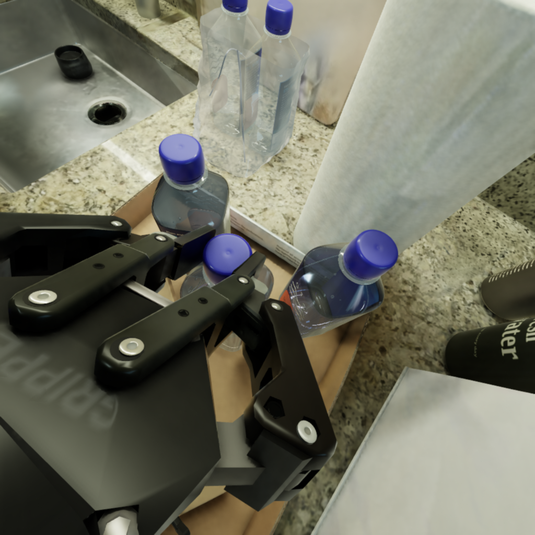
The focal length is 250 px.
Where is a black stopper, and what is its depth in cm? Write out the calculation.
Position in the image: (82, 69)
Edge pixels: (60, 68), (86, 55)
Size in pixels = sqrt((86 - 60)^2 + (68 - 55)^2) = 29 px
Real size ≈ 7.1 cm
Depth = focal length * real size / size in pixels = 250 * 7.1 / 29 = 61.2 cm
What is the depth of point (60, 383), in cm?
5.3
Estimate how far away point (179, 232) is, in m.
0.218
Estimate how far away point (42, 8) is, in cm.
60.9
